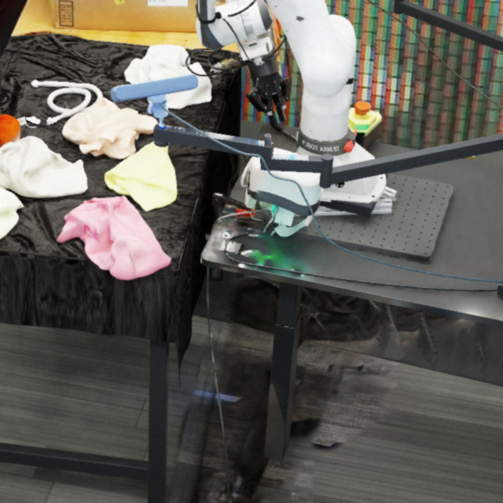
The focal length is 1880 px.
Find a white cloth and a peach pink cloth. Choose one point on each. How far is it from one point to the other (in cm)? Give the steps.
White cloth: at (16, 169), depth ≈ 430.3 cm
Peach pink cloth: at (112, 126), depth ≈ 443.8 cm
Offset across the image ≈ 24.2 cm
Depth offset = 443.8 − 430.3 = 13.5 cm
Total distance = √(offset across the image² + depth offset²) = √(24.2² + 13.5²) = 27.7 cm
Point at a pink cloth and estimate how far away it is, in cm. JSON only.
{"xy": [141, 251], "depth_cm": 407.4}
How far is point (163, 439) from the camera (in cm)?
448.2
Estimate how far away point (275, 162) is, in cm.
379.7
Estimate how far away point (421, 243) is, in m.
4.303
